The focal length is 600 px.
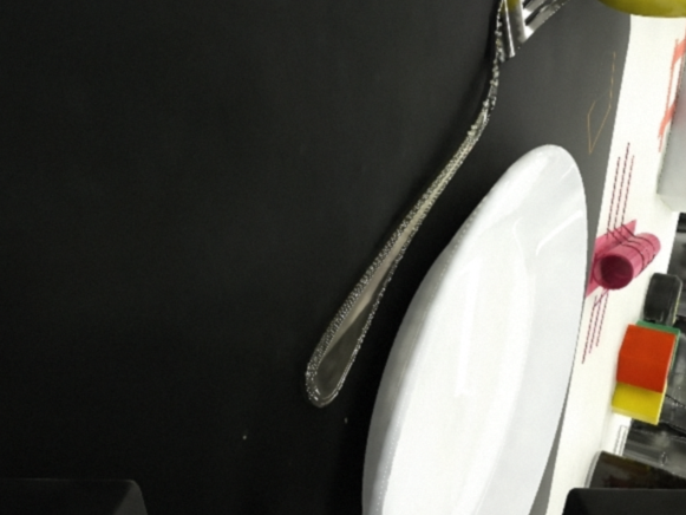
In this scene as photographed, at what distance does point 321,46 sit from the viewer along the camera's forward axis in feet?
0.398

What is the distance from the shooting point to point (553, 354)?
28.5cm

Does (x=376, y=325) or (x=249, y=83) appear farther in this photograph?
(x=376, y=325)

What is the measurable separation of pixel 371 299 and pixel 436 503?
102 mm

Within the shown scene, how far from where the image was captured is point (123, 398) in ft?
0.313

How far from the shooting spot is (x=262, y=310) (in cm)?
12.1

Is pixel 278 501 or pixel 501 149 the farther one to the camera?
pixel 501 149

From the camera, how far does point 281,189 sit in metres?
0.119

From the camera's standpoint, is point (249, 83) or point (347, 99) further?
point (347, 99)

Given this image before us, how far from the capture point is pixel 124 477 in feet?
0.324

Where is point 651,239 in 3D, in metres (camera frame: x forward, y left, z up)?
(0.508, -0.261, 0.015)

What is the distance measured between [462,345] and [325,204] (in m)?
0.094

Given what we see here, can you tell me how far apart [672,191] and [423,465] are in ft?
1.960

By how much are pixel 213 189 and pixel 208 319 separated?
0.024 m

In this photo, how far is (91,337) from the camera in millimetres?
88

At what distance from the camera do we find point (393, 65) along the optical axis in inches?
5.75

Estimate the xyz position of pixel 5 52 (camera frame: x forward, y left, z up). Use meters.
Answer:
(0.071, 0.040, 0.024)
